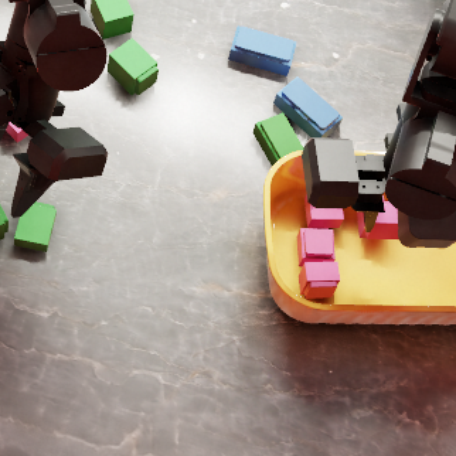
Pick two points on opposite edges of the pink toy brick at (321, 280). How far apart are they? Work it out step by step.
Real span ~ 3.9 cm
Edges: (298, 280), (339, 280)
Span in the image = 339 - 298 = 41 px
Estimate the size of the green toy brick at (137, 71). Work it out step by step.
Real span ~ 5.2 cm
Edges: (115, 49), (152, 86)
Span in the image = sqrt((152 - 115)**2 + (86 - 49)**2) = 52 px
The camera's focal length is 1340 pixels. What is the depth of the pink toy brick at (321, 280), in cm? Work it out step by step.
Distance = focal length * real span / span in the image = 1340 * 3.9 / 41 = 127.5 cm
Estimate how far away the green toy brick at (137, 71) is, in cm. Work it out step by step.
Distance = focal length * real span / span in the image = 1340 * 5.2 / 52 = 134.0 cm
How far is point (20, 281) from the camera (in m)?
1.241
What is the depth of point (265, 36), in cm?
138.2
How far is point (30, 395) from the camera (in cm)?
118.8
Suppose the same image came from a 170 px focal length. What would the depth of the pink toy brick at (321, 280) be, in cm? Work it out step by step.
Distance = focal length * real span / span in the image = 170 * 3.9 / 41 = 16.2 cm
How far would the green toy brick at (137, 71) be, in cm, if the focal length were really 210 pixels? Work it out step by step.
Distance = focal length * real span / span in the image = 210 * 5.2 / 52 = 21.0 cm
